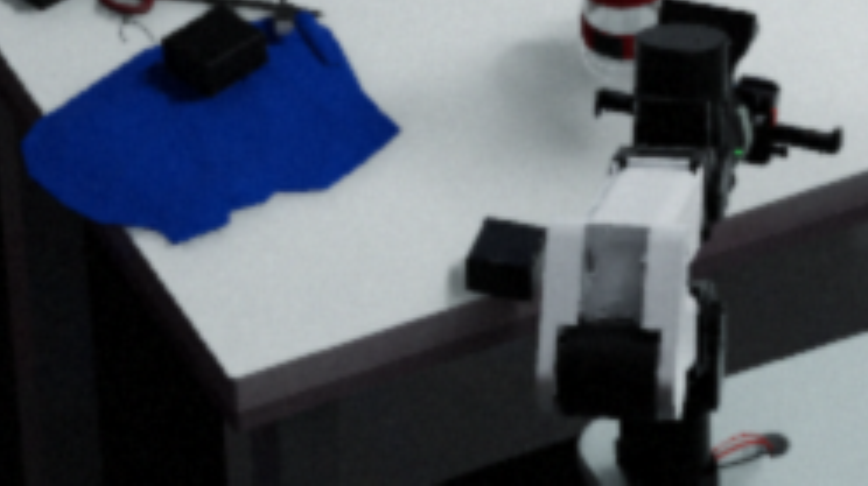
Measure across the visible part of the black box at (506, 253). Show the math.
True size ≈ 5.6 cm
Endpoints: (500, 296), (512, 220)
Apparent size = √((512 − 500)² + (296 − 220)²) = 77 px
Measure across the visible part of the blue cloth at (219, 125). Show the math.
True size ≈ 25.0 cm
Endpoints: (45, 189), (356, 75)
Apparent size = √((356 − 45)² + (189 − 75)²) = 331 px
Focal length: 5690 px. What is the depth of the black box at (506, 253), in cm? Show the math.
Distance = focal length × true size / apparent size = 5690 × 5.6 / 77 = 413.8 cm
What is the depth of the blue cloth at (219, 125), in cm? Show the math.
Distance = focal length × true size / apparent size = 5690 × 25.0 / 331 = 429.8 cm
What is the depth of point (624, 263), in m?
3.48
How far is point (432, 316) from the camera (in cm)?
395.2
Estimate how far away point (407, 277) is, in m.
3.98
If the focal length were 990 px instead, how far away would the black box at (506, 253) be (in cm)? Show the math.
Distance = focal length × true size / apparent size = 990 × 5.6 / 77 = 72.0 cm
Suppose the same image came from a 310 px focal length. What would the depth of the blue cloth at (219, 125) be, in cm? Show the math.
Distance = focal length × true size / apparent size = 310 × 25.0 / 331 = 23.4 cm
